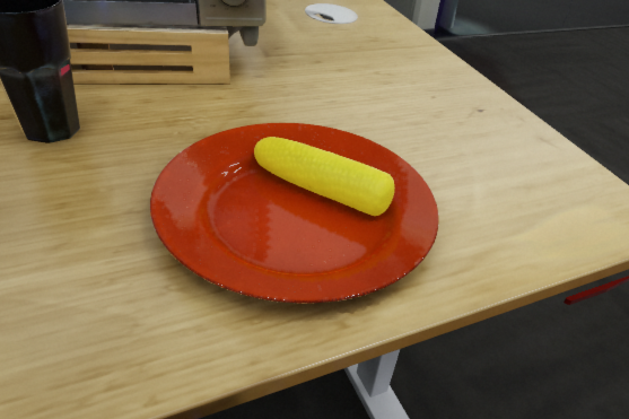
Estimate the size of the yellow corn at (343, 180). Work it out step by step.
Real size ≈ 14.6 cm
Opposite edges: (256, 145), (391, 199)
Size in the image = √((391 − 256)² + (199 − 145)²) = 145 px
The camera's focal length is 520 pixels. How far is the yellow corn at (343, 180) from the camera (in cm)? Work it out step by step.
Distance = focal length × real size ÷ size in the image = 520 × 14.6 ÷ 145 = 52.4 cm
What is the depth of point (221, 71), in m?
0.65
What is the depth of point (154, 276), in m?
0.41
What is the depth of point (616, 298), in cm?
169.8
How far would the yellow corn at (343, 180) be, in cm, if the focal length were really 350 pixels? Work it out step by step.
Distance = focal length × real size ÷ size in the image = 350 × 14.6 ÷ 145 = 35.2 cm
